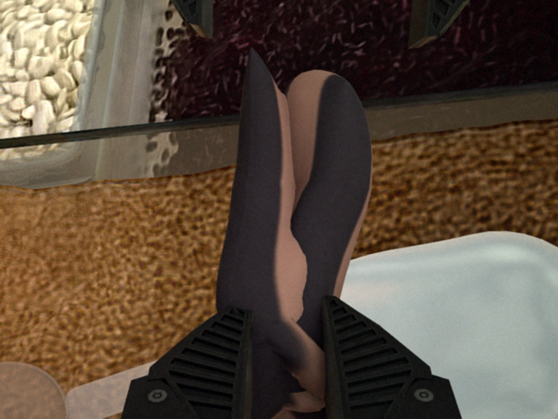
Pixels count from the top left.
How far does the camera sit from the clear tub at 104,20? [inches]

21.4 inches or so.

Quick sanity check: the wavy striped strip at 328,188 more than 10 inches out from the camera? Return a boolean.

false

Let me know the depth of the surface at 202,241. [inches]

Maybe 16.4 inches.

